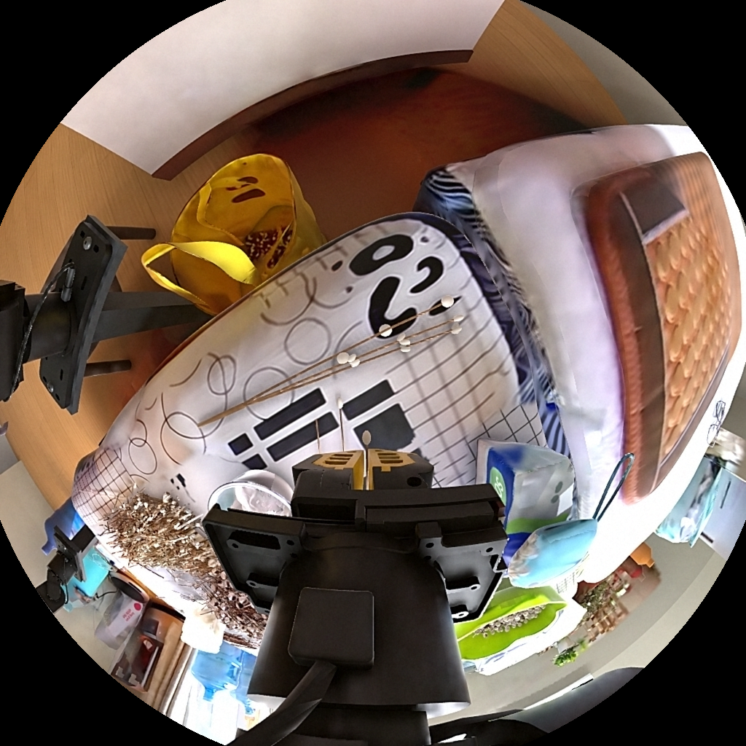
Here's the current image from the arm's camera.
- How far are you from the branching stem @ <448, 299>? Measure from the fingertips. Round it. Say it as you would aloud.
- twelve centimetres
- Compute the distance between the fingertips and the orange woven mat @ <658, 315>. Round it. Say it as you would aloud.
- thirty-six centimetres
